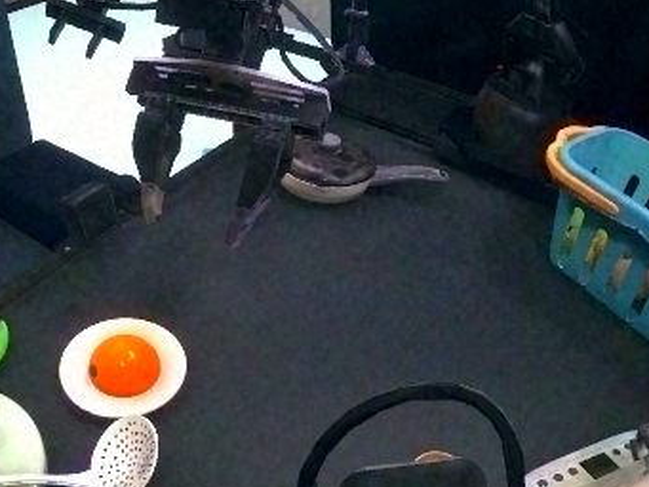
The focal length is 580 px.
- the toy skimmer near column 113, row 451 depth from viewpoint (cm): 35.7
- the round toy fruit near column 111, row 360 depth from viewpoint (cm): 39.9
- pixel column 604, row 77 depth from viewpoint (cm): 80.1
